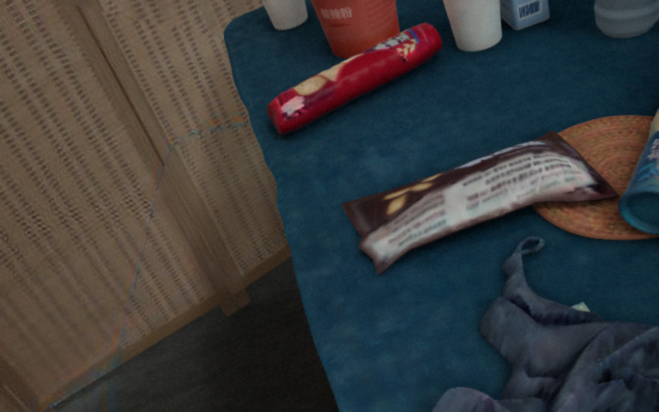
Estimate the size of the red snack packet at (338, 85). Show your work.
Real span ≈ 21.2 cm
Endpoints: (271, 120), (439, 34)
Span in pixels = √((439 − 271)² + (120 − 34)²) = 189 px
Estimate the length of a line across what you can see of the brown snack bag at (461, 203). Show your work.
Real span ≈ 19.4 cm
Endpoints: (361, 236), (587, 163)
Span in pixels = √((587 − 361)² + (236 − 163)²) = 237 px
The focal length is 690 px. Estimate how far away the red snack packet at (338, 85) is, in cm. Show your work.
Depth = focal length × real span ÷ span in pixels = 690 × 21.2 ÷ 189 = 77.4 cm
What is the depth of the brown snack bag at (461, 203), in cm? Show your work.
Depth = focal length × real span ÷ span in pixels = 690 × 19.4 ÷ 237 = 56.5 cm
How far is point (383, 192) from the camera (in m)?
0.619
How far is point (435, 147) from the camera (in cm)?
66.0
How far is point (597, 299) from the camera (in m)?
0.473
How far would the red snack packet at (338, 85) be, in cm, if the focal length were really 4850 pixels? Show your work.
Depth = focal length × real span ÷ span in pixels = 4850 × 21.2 ÷ 189 = 544.0 cm
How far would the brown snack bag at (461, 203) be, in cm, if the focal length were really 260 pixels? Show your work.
Depth = focal length × real span ÷ span in pixels = 260 × 19.4 ÷ 237 = 21.3 cm
